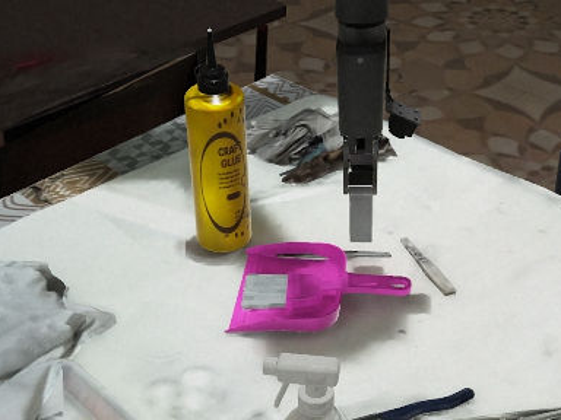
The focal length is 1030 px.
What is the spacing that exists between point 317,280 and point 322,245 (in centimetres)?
5.6

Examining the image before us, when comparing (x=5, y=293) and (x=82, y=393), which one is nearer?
(x=82, y=393)

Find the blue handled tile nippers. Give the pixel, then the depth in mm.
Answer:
[408, 414], 907 mm

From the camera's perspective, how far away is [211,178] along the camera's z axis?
1.071 metres

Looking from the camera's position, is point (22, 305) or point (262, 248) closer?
point (22, 305)

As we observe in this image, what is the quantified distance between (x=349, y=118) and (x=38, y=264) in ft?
1.211

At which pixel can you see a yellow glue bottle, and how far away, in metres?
[216,175], 1.068 metres

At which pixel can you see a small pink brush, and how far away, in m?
(304, 289), 1.044 m

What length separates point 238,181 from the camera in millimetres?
1083

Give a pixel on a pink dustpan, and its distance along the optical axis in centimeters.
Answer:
(313, 317), 102.9 centimeters

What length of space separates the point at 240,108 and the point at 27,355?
316 millimetres

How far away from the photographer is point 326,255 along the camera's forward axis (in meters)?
1.101

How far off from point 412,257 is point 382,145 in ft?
0.687

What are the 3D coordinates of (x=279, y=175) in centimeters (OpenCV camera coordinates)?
(-0.1, -4.1, 124.8)

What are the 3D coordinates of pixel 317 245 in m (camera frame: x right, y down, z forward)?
(0.040, 0.038, 1.099)

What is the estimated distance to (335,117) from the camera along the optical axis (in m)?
1.284

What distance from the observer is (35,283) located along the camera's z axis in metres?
1.038

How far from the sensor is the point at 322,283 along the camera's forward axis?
104.7 centimetres

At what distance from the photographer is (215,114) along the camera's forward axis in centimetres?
102.8

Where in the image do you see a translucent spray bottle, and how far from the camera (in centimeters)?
(319, 376), 73.7 centimeters

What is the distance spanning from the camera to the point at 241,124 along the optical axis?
1053mm

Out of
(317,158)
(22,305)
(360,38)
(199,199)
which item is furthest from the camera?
(317,158)
